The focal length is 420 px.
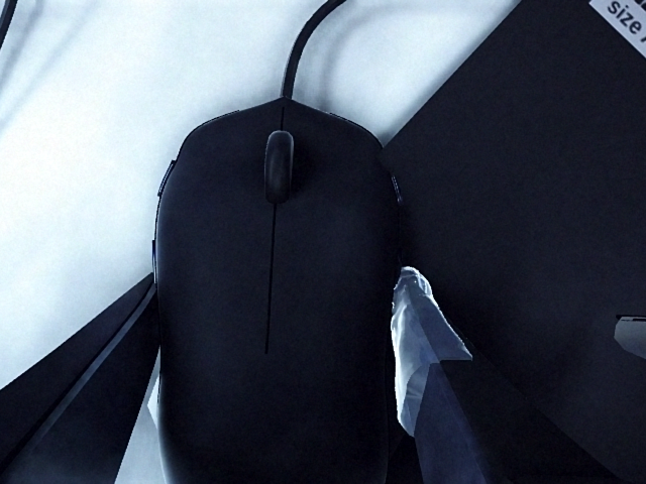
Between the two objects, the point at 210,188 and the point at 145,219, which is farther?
the point at 145,219

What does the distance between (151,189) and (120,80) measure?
0.036 meters

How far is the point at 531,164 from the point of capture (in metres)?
0.119

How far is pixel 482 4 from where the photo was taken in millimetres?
131

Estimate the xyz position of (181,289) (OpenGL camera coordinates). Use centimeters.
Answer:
(-3.3, -1.1, -9.6)

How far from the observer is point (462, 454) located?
0.069 metres

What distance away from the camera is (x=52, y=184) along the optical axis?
127 mm

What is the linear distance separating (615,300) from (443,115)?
0.074 m

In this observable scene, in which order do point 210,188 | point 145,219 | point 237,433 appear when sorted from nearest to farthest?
point 237,433 < point 210,188 < point 145,219

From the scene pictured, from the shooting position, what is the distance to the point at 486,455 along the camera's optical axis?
65mm

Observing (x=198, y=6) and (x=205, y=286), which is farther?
(x=198, y=6)

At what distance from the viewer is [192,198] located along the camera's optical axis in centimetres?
10.1

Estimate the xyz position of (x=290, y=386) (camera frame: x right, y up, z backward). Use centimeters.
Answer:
(-0.7, -3.0, -8.6)

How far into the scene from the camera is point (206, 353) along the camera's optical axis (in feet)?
0.295

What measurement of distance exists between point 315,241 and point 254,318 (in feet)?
0.072

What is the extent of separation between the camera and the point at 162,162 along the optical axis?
0.419ft

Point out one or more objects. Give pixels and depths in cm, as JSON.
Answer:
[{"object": "black mouse", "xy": [244, 240], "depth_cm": 9.6}]

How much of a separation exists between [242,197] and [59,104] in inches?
2.98
